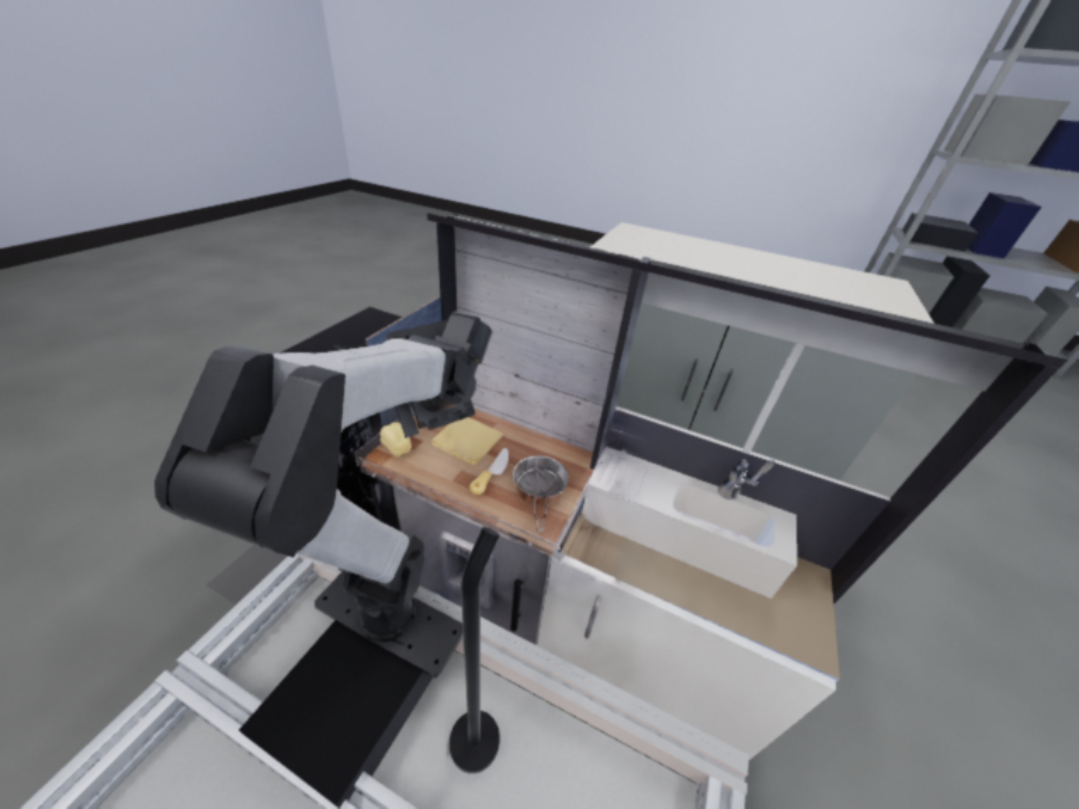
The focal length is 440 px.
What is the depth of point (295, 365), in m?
0.315
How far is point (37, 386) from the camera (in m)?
1.681
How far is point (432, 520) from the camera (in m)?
0.845
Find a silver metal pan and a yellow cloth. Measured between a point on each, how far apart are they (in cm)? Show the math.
Silver metal pan: pixel (544, 478), depth ≈ 81.6 cm
Yellow cloth: pixel (474, 440), depth ≈ 87.6 cm
Offset in the image plane ≈ 15.4 cm
Depth offset = 87.6 − 81.6 = 6.0 cm
Distance = √(offset in the image plane² + depth offset²) = √(15.4² + 6.0²) = 16.5 cm
